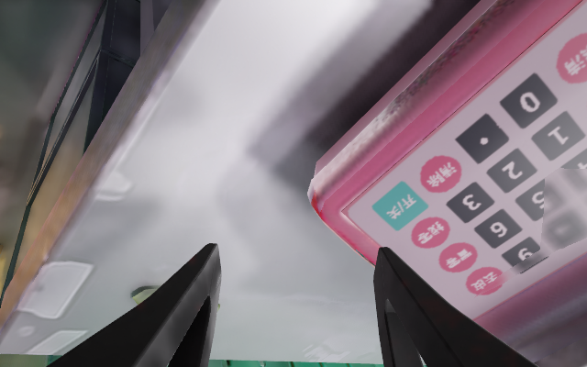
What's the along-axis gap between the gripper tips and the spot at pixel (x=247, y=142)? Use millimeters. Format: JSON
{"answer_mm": 66}

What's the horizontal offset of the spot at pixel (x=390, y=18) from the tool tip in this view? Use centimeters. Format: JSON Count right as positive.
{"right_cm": 3.4}

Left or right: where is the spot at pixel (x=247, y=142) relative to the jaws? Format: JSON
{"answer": "left"}

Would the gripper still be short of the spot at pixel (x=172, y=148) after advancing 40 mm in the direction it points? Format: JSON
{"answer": true}

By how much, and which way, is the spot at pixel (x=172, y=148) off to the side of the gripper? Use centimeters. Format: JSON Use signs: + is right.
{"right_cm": -5.3}

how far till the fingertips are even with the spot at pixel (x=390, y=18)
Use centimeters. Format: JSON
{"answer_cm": 7.3}

